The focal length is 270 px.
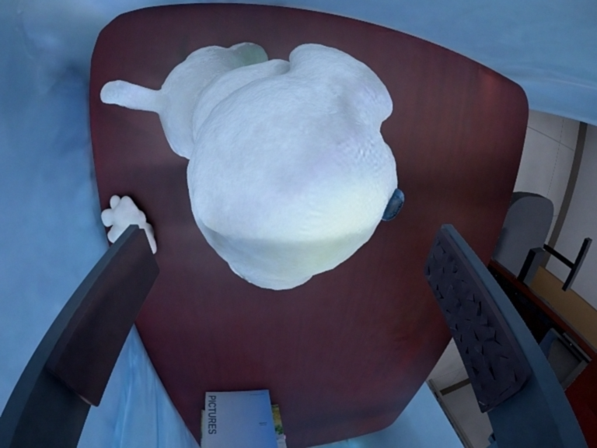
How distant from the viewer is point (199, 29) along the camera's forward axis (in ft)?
0.656

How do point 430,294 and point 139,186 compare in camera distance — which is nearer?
point 139,186

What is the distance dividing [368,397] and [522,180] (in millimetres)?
1676

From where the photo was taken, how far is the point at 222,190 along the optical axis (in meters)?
0.084

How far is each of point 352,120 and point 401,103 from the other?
0.769 feet

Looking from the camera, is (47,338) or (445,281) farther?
(445,281)

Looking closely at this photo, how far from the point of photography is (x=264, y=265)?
0.098 meters

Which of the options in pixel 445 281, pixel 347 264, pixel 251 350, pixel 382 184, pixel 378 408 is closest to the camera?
pixel 445 281

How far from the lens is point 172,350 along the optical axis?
0.360m

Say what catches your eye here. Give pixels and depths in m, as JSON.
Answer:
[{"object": "white plush dog", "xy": [260, 139], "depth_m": 0.079}]

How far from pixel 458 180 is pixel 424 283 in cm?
17.4

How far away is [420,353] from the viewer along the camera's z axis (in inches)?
19.57

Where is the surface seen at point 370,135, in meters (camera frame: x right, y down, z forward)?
(0.025, -0.031, 0.087)

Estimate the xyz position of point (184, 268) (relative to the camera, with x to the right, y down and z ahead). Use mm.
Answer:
(-139, 54, 305)

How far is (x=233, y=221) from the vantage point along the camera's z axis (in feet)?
0.284

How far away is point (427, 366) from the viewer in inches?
21.22

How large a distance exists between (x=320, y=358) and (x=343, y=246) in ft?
1.323

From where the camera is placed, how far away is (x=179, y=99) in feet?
0.530
